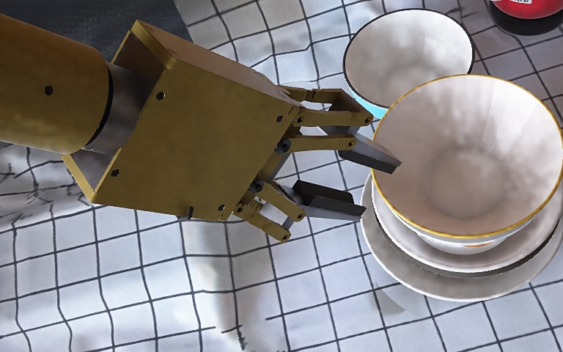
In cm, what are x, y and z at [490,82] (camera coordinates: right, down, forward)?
(18.1, -8.1, 55.7)

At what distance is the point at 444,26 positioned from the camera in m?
0.703

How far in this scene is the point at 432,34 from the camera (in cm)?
72.2

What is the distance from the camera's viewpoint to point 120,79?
0.944 feet

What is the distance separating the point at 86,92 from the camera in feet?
0.874

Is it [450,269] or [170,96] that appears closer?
[170,96]

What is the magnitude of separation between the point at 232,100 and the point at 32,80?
10.2cm

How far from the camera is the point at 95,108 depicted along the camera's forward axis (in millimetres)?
271

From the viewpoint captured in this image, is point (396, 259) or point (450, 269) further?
point (396, 259)

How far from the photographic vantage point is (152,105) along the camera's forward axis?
0.292m

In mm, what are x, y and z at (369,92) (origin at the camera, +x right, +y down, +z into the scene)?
(100, -96, 732)

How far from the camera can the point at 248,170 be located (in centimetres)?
36.0

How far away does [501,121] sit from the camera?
0.567m

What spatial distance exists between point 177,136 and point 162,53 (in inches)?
1.68

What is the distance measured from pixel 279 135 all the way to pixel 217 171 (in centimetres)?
4.1

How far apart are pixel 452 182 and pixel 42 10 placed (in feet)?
1.369

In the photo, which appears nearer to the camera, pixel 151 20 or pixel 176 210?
pixel 176 210
